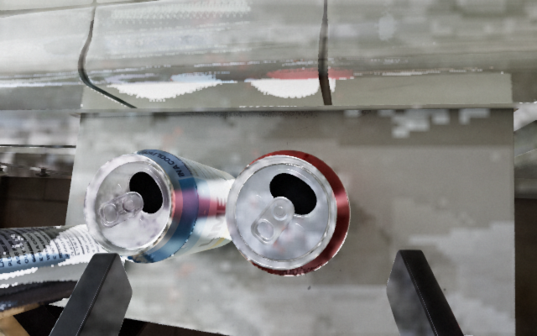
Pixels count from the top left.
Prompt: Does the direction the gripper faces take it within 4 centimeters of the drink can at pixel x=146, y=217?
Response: No.

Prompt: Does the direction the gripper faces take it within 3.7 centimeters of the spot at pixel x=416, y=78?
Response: No.

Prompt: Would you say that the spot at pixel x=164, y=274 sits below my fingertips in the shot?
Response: Yes.

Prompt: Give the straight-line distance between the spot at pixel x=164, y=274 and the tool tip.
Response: The fingertips are 21.4 centimeters from the spot at pixel x=164, y=274.

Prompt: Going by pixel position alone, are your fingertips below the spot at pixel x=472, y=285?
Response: No.

